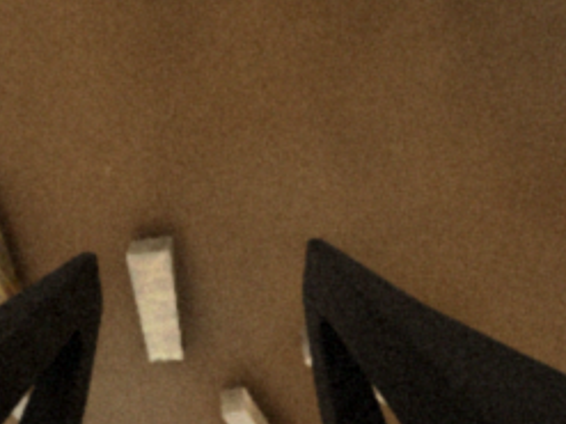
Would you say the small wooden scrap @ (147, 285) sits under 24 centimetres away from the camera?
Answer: Yes
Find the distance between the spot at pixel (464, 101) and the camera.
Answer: Approximately 12.4 centimetres
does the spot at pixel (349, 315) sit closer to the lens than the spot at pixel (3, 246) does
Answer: Yes
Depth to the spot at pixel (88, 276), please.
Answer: Approximately 8.0 centimetres
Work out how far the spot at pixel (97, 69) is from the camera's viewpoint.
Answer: Approximately 10.5 centimetres
